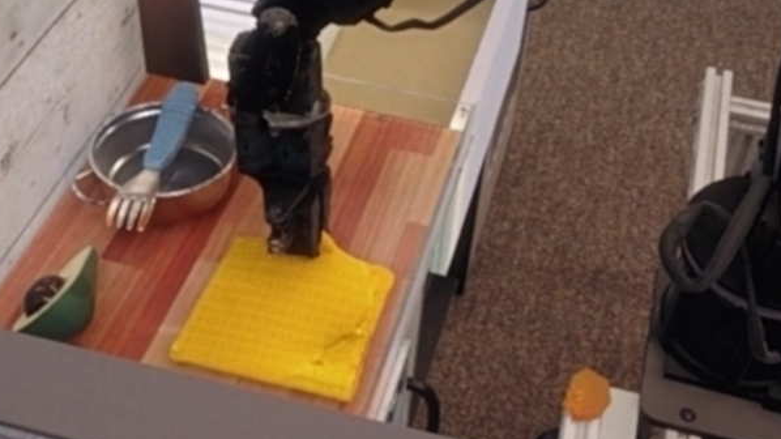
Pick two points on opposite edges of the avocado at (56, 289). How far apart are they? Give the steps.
Real size: about 3.8 cm
Edge pixels: (31, 283), (96, 299)
Apparent size = sqrt((96 - 31)^2 + (299 - 283)^2) = 67 px
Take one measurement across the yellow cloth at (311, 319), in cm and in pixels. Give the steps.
Real size: about 10.6 cm
Edge pixels: (209, 282), (369, 340)
Apparent size = sqrt((369 - 209)^2 + (340 - 282)^2) = 170 px
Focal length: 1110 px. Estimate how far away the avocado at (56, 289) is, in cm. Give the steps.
Depth = focal length * real size / apparent size = 1110 * 3.8 / 67 = 63.0 cm
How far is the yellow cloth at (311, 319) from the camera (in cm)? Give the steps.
Depth = focal length * real size / apparent size = 1110 * 10.6 / 170 = 69.2 cm
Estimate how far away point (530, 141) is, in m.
1.610
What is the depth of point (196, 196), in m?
0.711
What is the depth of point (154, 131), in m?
0.774
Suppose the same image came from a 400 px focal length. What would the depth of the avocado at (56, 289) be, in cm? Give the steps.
Depth = focal length * real size / apparent size = 400 * 3.8 / 67 = 22.7 cm
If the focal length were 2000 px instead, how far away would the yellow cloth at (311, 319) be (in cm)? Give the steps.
Depth = focal length * real size / apparent size = 2000 * 10.6 / 170 = 124.7 cm
